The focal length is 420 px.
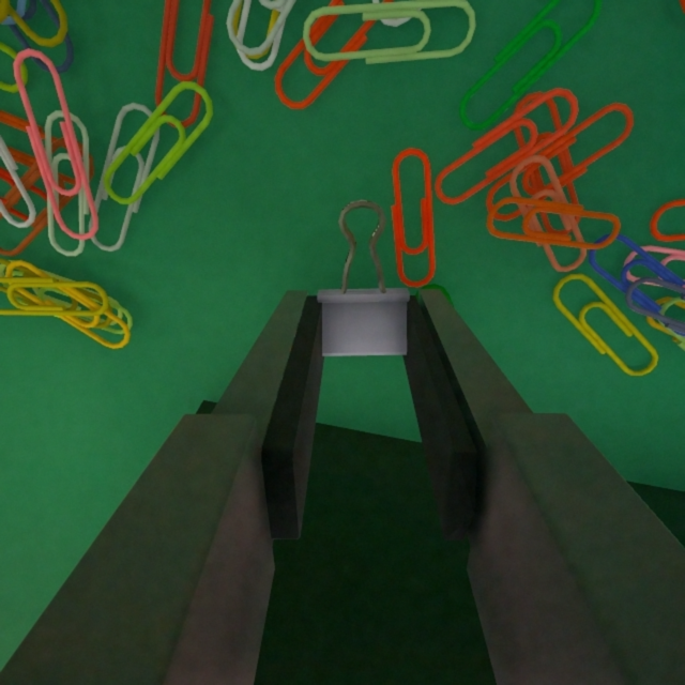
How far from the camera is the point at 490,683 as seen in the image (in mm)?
61

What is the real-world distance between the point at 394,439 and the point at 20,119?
104 mm

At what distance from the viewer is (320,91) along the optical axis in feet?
0.248

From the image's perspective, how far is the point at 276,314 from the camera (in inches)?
2.75

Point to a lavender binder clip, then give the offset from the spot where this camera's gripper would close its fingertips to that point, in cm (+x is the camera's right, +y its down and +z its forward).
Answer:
(351, 329), offset (-0.2, 0.1, -0.6)

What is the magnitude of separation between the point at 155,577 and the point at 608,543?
2.7cm

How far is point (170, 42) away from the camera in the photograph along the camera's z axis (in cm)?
7.3

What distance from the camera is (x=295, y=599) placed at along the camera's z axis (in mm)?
66

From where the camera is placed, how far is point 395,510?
87 millimetres

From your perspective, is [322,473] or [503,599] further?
[322,473]

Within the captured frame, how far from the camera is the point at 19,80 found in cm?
7.2

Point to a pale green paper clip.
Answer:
(383, 8)

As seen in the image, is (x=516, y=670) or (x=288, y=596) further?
(x=288, y=596)

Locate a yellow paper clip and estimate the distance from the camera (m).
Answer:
(595,343), 0.095 m

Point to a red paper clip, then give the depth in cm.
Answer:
(506, 166), 7.9 cm

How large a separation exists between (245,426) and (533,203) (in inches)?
2.68

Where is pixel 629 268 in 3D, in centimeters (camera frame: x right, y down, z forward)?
(5.9, -1.5, 8.6)

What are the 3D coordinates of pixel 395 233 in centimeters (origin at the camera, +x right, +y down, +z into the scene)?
(1.1, -2.2, 8.6)

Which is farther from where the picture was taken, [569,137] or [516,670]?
[569,137]

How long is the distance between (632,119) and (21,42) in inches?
4.27

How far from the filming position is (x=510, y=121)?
75 mm
